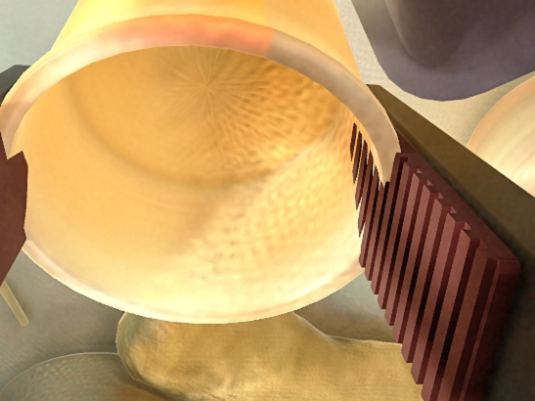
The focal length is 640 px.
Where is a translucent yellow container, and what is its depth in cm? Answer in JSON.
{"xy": [209, 168], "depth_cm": 13.2}
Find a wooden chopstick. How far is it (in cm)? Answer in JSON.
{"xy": [20, 312], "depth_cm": 38.8}
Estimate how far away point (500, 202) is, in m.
0.069
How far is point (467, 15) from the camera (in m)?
0.208
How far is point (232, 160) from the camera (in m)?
0.130
